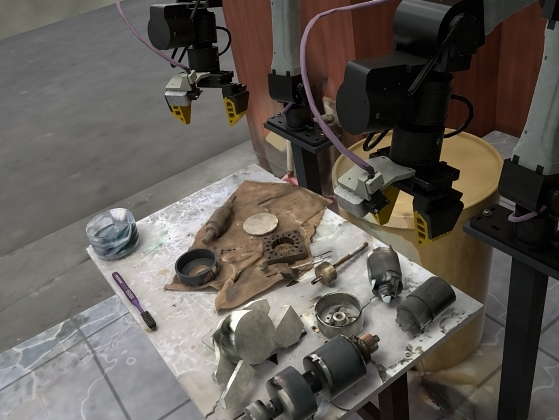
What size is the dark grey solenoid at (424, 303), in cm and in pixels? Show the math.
True span ≈ 8.9 cm
Opposite edges: (400, 324), (449, 284)
Span in the image = sqrt((449 - 400)^2 + (324 - 284)^2) = 63 px
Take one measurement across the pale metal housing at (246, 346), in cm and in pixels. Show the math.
True span ≈ 7.9 cm
Opposite edges: (220, 321), (261, 361)
Span in the image = sqrt((261 - 220)^2 + (361 - 321)^2) = 57 px
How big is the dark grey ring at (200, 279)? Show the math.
True span ≈ 7.3 cm
Opposite edges: (176, 274), (218, 260)
Span in the image = sqrt((218 - 176)^2 + (274 - 260)^2) = 44 px
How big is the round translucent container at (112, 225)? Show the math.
True span ≈ 8.8 cm
Opposite edges: (90, 242), (136, 224)
Span in the image = sqrt((136 - 90)^2 + (242 - 224)^2) = 49 px
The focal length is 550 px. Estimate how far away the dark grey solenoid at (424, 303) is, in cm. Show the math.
Distance from the camera = focal length * true span / span in the image = 550 * 8.9 / 63 = 77.7 cm
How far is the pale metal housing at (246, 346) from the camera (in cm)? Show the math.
Distance from the camera = focal length * true span / span in the image = 550 * 7.9 / 57 = 76.2 cm
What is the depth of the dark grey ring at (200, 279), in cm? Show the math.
Distance from the camera = focal length * true span / span in the image = 550 * 7.3 / 44 = 91.2 cm
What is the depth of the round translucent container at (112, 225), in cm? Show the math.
Distance from the camera = focal length * true span / span in the image = 550 * 8.8 / 49 = 98.8 cm
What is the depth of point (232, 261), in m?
0.959
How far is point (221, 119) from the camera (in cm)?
274.3
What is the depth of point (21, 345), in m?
1.566
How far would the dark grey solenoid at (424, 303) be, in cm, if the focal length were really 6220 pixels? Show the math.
Distance from the camera = focal length * true span / span in the image = 6220 * 8.9 / 63 = 878.7 cm
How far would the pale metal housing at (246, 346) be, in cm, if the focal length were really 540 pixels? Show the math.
Distance from the camera = focal length * true span / span in the image = 540 * 7.9 / 57 = 74.8 cm
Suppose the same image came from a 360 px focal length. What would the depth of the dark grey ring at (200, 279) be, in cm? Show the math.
Distance from the camera = focal length * true span / span in the image = 360 * 7.3 / 44 = 59.7 cm
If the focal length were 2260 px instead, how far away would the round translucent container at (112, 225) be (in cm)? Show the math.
Distance from the camera = focal length * true span / span in the image = 2260 * 8.8 / 49 = 405.9 cm
